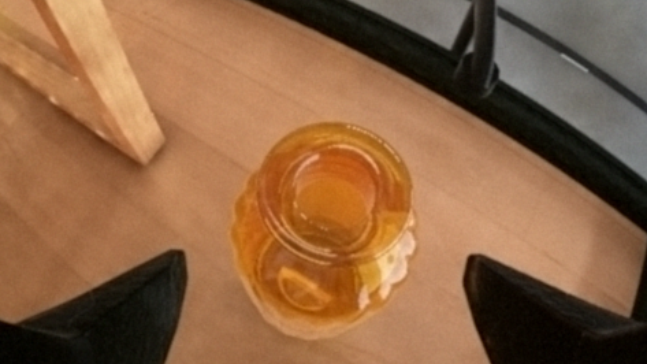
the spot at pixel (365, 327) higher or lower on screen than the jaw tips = lower
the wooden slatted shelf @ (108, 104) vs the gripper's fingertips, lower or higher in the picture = higher
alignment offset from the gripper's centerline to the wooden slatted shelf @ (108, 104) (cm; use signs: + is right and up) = -8.6, 4.1
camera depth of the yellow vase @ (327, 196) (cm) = 16.9
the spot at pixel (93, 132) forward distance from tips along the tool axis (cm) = 11.6
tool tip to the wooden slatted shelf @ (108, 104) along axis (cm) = 6.1
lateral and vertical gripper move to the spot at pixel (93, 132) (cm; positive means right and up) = -12.5, 2.0
